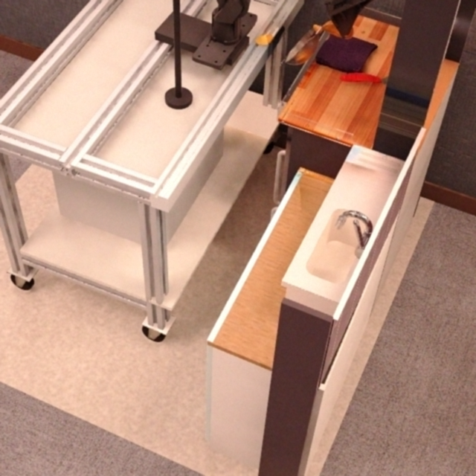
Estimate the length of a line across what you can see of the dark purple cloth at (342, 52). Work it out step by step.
Actual size ≈ 10.3 cm
Endpoints: (321, 46), (366, 60)
Size in pixels = √((366 − 321)² + (60 − 46)²) = 47 px
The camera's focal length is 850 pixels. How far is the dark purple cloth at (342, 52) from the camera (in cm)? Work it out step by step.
Depth = focal length × actual size ÷ size in pixels = 850 × 10.3 ÷ 47 = 186.3 cm
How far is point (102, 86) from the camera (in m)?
1.86
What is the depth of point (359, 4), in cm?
172.2
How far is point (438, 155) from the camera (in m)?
2.26
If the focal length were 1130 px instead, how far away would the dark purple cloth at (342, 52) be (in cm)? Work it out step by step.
Depth = focal length × actual size ÷ size in pixels = 1130 × 10.3 ÷ 47 = 247.6 cm
